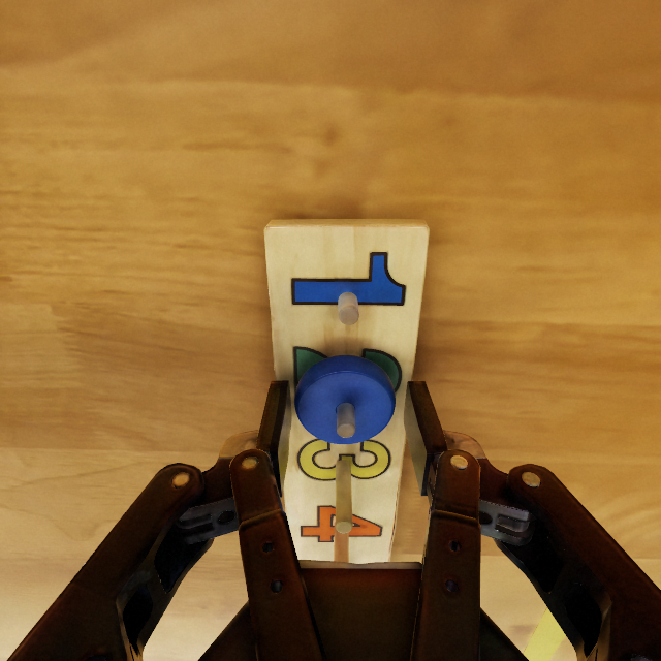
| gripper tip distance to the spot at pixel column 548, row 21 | 0.136 m |
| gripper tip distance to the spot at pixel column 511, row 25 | 0.131 m |
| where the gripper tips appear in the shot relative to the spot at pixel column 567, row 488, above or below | above |
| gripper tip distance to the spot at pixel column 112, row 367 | 0.099 m |
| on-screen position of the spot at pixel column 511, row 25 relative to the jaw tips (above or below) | above |
